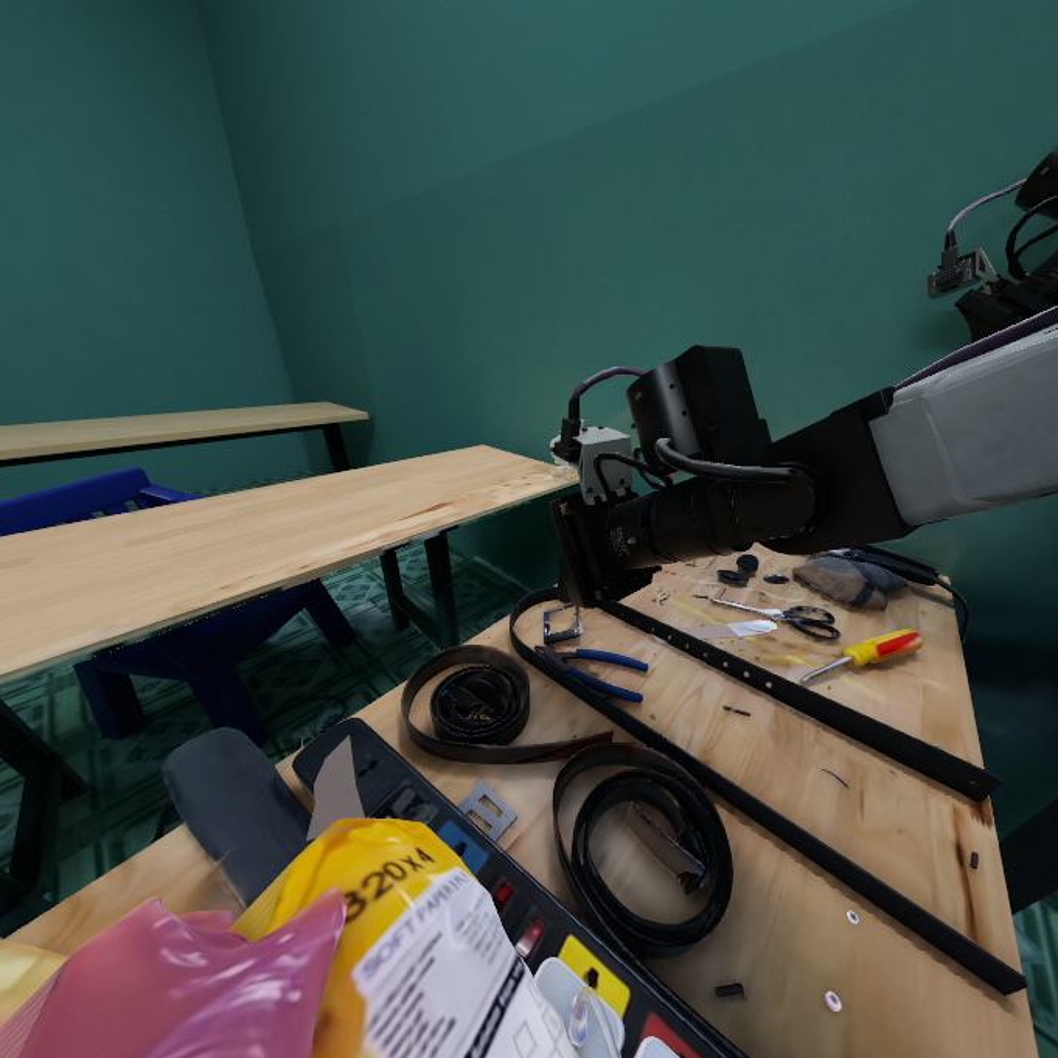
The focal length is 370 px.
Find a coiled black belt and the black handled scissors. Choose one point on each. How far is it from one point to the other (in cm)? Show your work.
Coiled black belt: pixel (689, 844), depth ≈ 25.2 cm
Black handled scissors: pixel (769, 612), depth ≈ 51.4 cm
Difference across the image ≈ 24.0 cm
Depth difference = 51.4 − 25.2 = 26.2 cm
Distance = √(difference across the image² + depth difference²) = √(24.0² + 26.2²) = 35.5 cm
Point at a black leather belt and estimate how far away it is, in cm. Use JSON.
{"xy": [894, 904], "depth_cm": 24.0}
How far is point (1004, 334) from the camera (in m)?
0.137
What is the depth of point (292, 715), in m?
0.973
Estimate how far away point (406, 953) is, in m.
0.133
